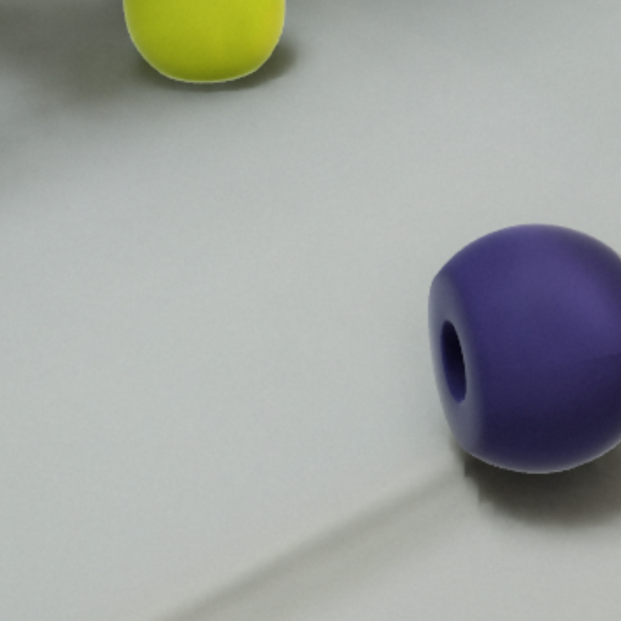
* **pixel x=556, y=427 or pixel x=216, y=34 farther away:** Pixel x=216, y=34.
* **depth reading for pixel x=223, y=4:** 24.3 cm.
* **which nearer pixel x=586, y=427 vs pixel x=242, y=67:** Pixel x=586, y=427.
